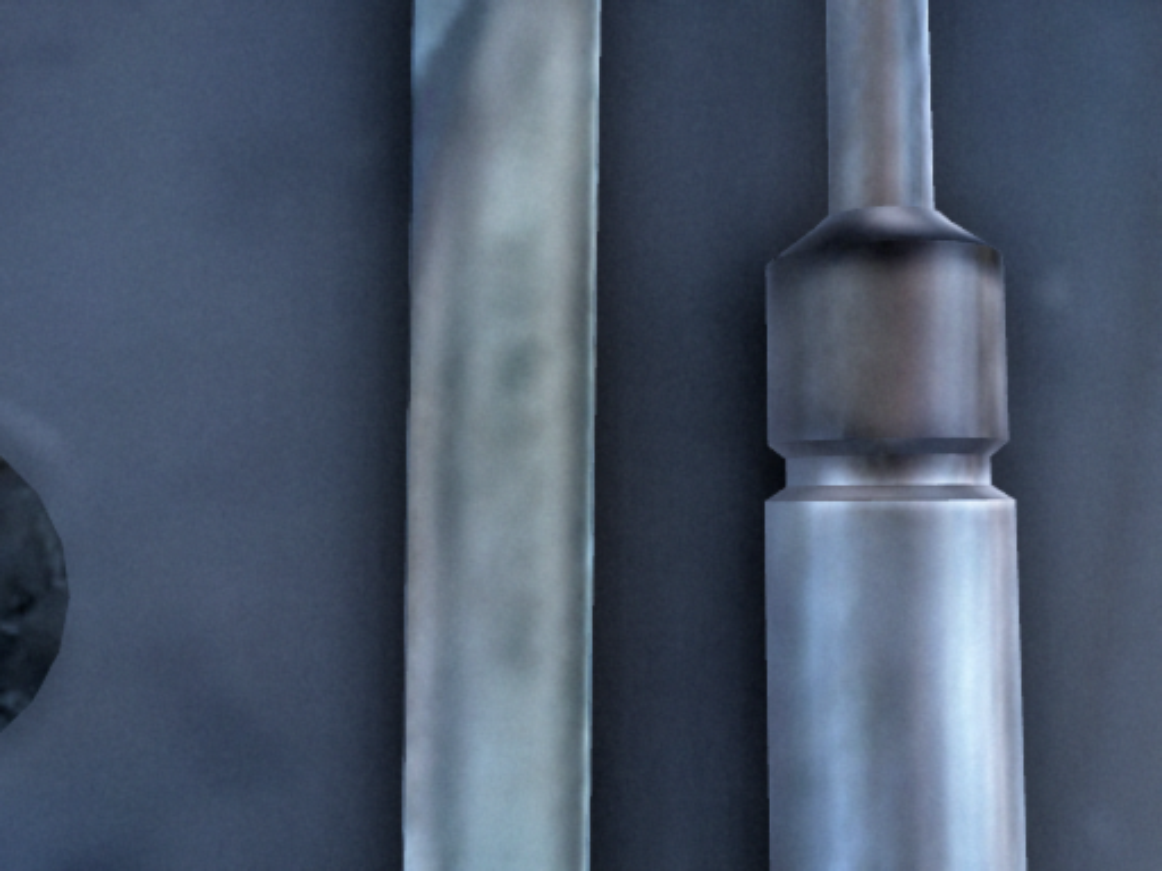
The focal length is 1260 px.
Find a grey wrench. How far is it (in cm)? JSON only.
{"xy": [500, 441], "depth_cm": 8.5}
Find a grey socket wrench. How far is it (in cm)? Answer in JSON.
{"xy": [902, 352], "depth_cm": 7.7}
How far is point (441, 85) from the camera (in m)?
0.087
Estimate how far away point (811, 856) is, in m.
0.078
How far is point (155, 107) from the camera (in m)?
0.093
